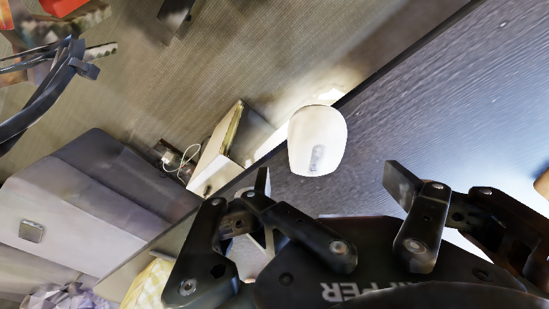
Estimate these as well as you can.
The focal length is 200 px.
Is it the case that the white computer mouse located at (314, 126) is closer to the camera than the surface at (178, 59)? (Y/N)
Y
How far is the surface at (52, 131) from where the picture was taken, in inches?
approximately 42.9in
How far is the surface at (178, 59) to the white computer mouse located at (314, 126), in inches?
approximately 35.0in
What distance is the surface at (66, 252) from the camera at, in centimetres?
approximately 99.2cm
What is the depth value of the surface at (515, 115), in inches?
approximately 8.5in
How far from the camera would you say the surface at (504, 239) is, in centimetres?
approximately 8.7cm
